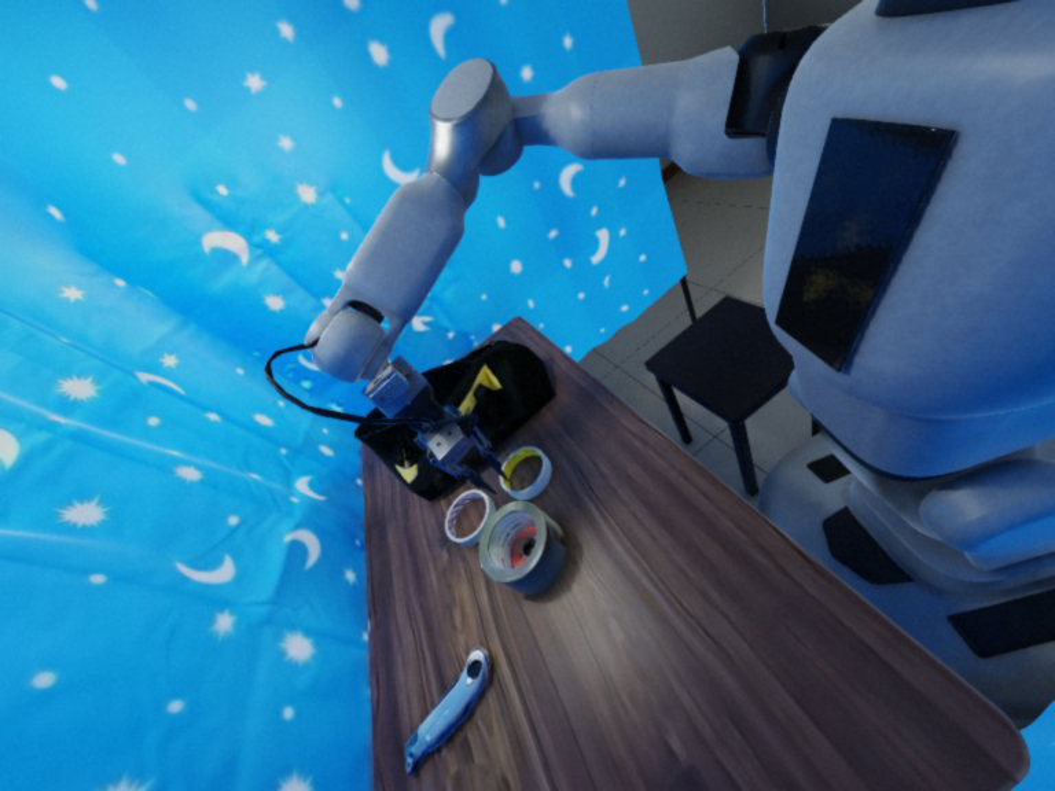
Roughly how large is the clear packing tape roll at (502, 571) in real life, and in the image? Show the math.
Actual size ≈ 12.9 cm
Edge pixels: (484, 528), (562, 567)
Apparent size = √((562 − 484)² + (567 − 528)²) = 87 px
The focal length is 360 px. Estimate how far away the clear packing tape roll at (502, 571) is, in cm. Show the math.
Depth = focal length × actual size / apparent size = 360 × 12.9 / 87 = 53.4 cm
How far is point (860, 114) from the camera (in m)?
0.220
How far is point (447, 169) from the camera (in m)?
0.458
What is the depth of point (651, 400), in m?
1.535
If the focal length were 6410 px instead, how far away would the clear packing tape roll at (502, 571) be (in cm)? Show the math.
Depth = focal length × actual size / apparent size = 6410 × 12.9 / 87 = 950.4 cm
